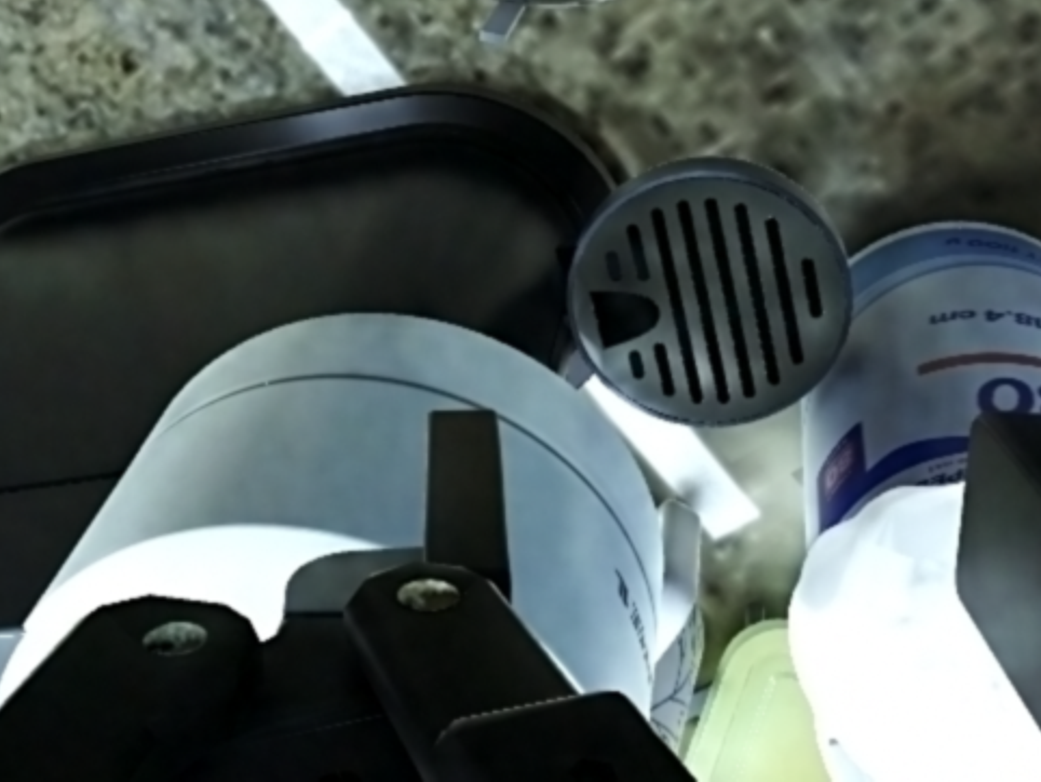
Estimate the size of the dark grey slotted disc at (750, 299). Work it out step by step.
Physical size ≈ 8.9 cm
Endpoints: (570, 263), (850, 319)
Size in pixels = √((850 − 570)² + (319 − 263)²) = 286 px
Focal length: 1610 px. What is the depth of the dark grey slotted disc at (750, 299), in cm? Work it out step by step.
Depth = focal length × physical size ÷ size in pixels = 1610 × 8.9 ÷ 286 = 50.1 cm
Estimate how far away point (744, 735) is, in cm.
62.3
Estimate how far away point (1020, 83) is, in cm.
54.1
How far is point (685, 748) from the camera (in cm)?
68.0
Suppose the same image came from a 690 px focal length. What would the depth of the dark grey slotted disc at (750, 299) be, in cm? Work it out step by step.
Depth = focal length × physical size ÷ size in pixels = 690 × 8.9 ÷ 286 = 21.5 cm
